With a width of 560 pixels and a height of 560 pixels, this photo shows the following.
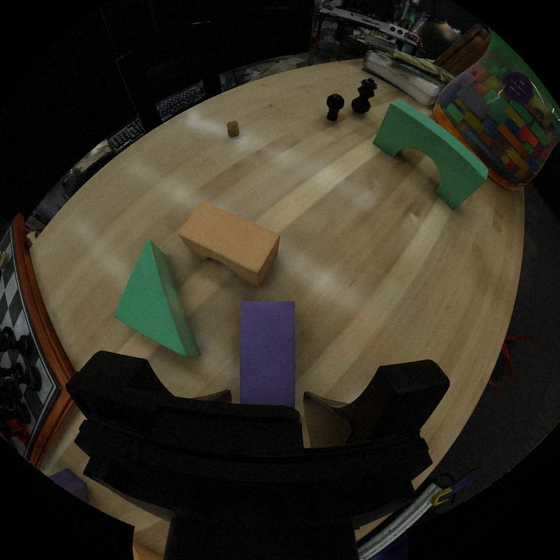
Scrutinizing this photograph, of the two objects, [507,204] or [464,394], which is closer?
[464,394]

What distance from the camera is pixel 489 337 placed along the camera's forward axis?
0.628ft

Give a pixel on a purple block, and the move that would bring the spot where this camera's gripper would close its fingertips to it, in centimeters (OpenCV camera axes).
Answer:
[259,384], offset (-0.5, -1.4, -0.9)

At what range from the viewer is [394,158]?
261 millimetres

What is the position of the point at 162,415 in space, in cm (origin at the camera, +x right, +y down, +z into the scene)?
(-2.4, 2.7, 3.6)

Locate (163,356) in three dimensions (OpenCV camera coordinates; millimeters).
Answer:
(-103, 68, 175)

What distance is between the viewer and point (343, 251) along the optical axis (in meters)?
0.21

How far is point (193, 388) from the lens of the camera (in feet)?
0.55

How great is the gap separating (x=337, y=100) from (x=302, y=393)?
355 mm

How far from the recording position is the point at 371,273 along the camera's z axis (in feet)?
0.68

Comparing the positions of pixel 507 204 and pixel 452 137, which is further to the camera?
pixel 507 204

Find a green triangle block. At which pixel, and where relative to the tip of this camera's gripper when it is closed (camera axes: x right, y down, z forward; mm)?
(160,319), offset (-79, -54, 0)

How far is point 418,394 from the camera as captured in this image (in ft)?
0.14

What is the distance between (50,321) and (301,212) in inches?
12.88

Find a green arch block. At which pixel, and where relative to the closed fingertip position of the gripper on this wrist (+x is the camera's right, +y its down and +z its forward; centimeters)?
(453,184), offset (23.4, -20.8, 6.5)

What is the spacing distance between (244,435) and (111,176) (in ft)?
1.16

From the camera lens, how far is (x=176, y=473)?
2.5 cm

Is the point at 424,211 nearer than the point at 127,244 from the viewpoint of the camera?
No

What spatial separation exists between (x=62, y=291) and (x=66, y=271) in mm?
25

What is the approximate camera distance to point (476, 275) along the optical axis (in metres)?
0.21
